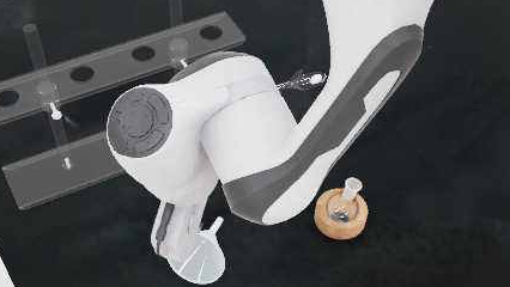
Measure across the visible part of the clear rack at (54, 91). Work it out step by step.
Physical size ~ 34.8 cm
Edge pixels: (27, 117), (245, 35)
Apparent size = sqrt((245 - 27)**2 + (117 - 35)**2) = 233 px
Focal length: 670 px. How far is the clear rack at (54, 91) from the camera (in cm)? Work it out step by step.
Depth = focal length * physical size / apparent size = 670 * 34.8 / 233 = 100.1 cm
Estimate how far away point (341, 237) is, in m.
1.03
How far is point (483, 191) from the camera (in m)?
1.10
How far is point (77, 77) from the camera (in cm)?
125.3
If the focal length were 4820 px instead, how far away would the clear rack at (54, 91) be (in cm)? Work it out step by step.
Depth = focal length * physical size / apparent size = 4820 * 34.8 / 233 = 719.9 cm
